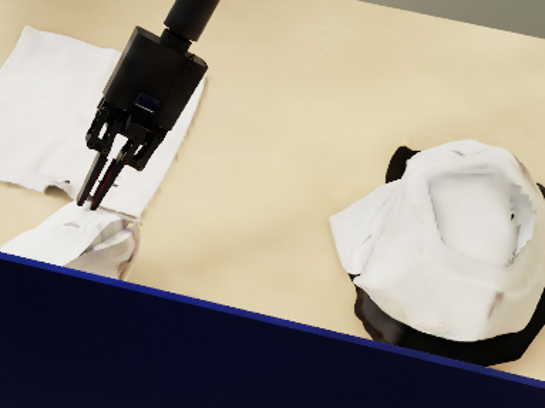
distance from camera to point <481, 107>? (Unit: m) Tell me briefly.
I'd estimate 1.92 m.
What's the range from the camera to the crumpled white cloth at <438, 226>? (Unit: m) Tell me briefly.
I'd say 1.65 m.
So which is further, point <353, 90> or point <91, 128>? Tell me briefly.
Point <353, 90> is further away.
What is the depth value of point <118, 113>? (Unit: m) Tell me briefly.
1.57 m from the camera.
